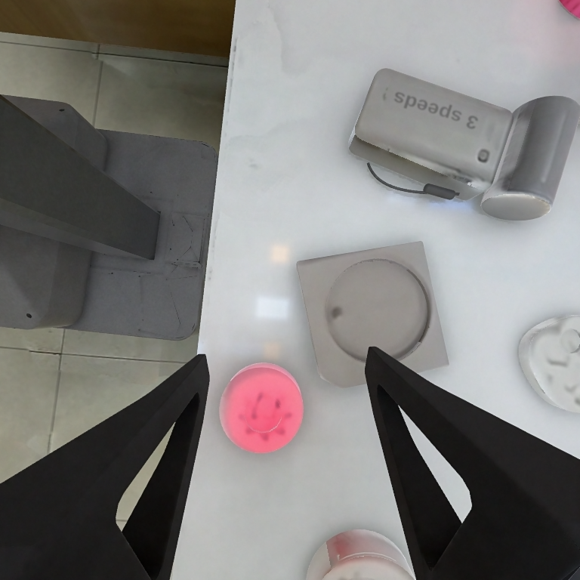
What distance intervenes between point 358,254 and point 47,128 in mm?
702

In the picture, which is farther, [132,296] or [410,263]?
[132,296]

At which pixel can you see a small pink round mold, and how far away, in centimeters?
(264,408), 16.4 centimeters

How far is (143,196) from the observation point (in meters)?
0.696

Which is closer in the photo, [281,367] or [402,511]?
[402,511]

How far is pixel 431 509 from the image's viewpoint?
81 millimetres

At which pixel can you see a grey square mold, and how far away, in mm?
(367,316), 171 mm

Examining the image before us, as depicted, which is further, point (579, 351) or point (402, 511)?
point (579, 351)

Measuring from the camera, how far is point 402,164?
0.566 feet

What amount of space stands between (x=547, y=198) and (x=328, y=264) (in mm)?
123

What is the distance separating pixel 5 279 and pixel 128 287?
212 millimetres

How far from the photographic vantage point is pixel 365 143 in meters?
0.168

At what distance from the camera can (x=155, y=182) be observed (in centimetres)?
69.6

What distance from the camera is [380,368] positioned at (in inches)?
3.89

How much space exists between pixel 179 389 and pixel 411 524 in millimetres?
78

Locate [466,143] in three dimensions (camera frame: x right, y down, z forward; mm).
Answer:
(105, -87, 167)

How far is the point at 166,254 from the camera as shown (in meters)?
0.687

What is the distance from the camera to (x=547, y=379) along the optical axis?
17.3 centimetres

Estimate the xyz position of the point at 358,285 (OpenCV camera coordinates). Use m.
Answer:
(0.042, -0.003, 0.172)

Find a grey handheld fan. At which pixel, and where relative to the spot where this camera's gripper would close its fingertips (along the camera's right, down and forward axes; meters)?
(400, 112), offset (0.067, -0.135, 0.052)
